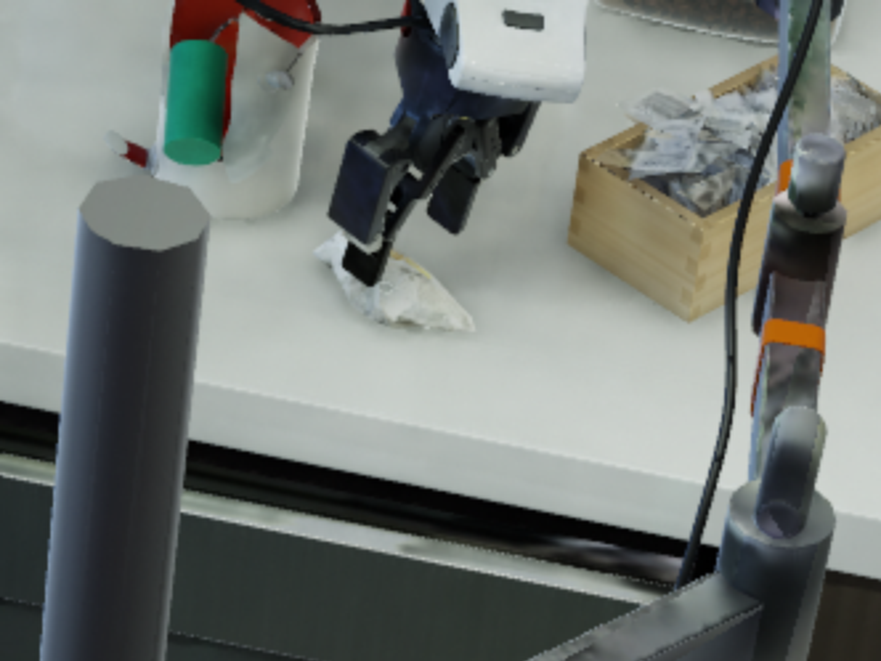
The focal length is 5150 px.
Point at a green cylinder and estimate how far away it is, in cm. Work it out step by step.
Location: (184, 120)
Opposite edges: (191, 164), (199, 39)
Size in pixels = √((199 − 191)² + (164 − 39)²) = 125 px
Real size ≈ 6.6 cm
Depth = focal length × real size / size in pixels = 5150 × 6.6 / 125 = 271.9 cm
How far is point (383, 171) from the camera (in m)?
2.549
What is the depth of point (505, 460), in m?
2.619
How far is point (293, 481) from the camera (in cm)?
265.2
